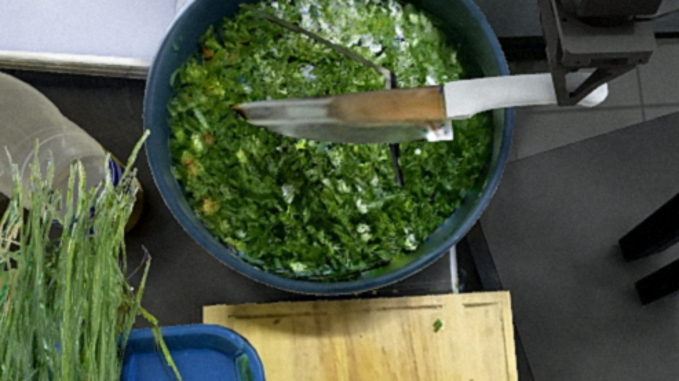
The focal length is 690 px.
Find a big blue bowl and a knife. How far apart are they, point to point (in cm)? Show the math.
Big blue bowl: pixel (196, 11), depth: about 71.9 cm
Knife: pixel (378, 123), depth: about 57.8 cm
Offset in the image plane: about 24.4 cm
Depth offset = 71.9 - 57.8 = 14.1 cm
Total distance = sqrt(offset in the image plane^2 + depth offset^2) = sqrt(24.4^2 + 14.1^2) = 28.2 cm
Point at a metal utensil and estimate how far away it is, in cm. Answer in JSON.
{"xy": [390, 74], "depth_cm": 67.5}
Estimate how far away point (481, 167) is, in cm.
72.7
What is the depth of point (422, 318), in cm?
76.5
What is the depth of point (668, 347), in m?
1.39
